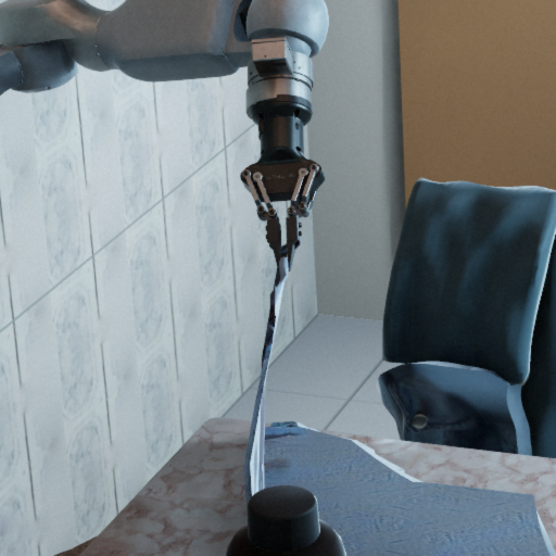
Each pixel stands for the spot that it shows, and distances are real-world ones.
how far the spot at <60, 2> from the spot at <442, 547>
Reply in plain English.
It's about 80 centimetres.
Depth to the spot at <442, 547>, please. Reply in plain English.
Roughly 255 centimetres from the viewpoint.
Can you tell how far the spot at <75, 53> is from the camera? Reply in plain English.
That's 269 centimetres.
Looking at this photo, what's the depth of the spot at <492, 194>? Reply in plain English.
I'd estimate 300 centimetres.
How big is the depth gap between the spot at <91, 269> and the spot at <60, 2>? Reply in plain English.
by 135 centimetres
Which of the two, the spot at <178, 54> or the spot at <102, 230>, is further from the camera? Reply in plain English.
It's the spot at <102, 230>.
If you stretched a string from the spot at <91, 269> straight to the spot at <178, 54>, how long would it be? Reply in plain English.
roughly 149 centimetres
